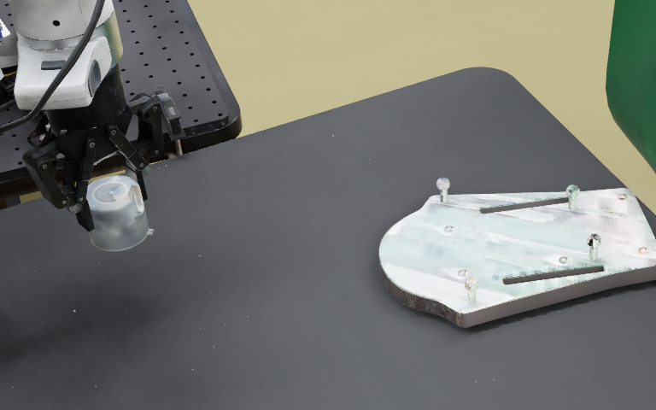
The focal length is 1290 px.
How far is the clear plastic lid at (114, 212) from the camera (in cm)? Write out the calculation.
Actual size ≈ 7.5 cm
Endpoints: (104, 177), (126, 249)
Size in the image = √((126 - 104)² + (249 - 177)²) = 75 px
Depth = focal length × actual size / size in the image = 1290 × 7.5 / 75 = 129.0 cm
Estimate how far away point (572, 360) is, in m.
1.20
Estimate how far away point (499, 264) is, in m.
1.28
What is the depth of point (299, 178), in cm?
145.7
